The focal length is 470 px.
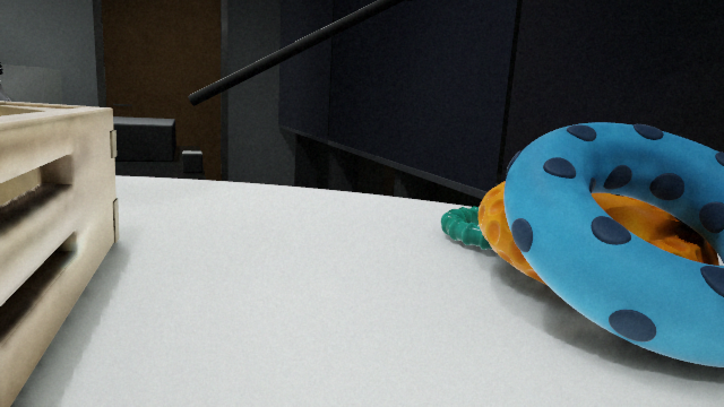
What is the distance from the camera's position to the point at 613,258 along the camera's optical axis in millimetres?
121

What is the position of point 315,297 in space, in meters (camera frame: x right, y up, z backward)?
(-0.015, -0.031, -0.154)

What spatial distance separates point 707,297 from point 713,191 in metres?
0.061

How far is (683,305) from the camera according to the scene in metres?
0.114

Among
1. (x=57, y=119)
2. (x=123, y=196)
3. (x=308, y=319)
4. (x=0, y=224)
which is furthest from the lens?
(x=123, y=196)

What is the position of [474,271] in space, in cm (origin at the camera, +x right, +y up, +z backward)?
(4.6, -2.8, -19.1)

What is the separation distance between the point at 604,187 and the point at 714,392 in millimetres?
75

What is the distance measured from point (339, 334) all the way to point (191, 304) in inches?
1.85

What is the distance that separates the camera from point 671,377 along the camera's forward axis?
0.397ft

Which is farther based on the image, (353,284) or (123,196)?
(123,196)

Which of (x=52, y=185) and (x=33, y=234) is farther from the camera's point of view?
(x=52, y=185)

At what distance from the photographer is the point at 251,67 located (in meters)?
0.946

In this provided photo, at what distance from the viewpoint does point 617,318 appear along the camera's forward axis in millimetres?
120

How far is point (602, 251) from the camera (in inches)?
4.84

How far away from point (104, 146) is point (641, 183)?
0.195 m

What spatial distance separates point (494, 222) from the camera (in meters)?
0.181

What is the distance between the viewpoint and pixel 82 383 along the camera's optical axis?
0.100 m

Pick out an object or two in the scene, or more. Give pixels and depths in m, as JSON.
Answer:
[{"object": "blue ring", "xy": [683, 182], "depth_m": 0.163}]
